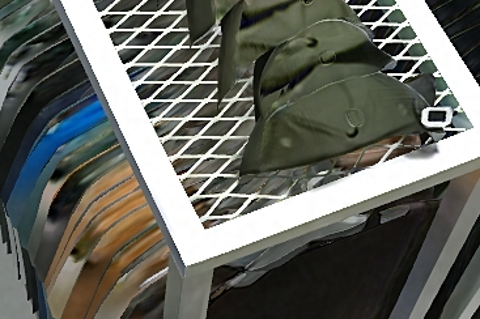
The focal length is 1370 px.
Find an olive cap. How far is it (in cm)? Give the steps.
Position in the image: (339, 59)
Endpoints: (305, 28), (327, 84)
Apparent size = √((327 − 305)² + (84 − 28)²) = 60 px
True size ≈ 6.5 cm
Depth = focal length × true size ÷ apparent size = 1370 × 6.5 ÷ 60 = 148.4 cm
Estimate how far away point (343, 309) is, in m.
1.929
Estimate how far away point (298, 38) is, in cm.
142.6
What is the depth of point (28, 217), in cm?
181.1
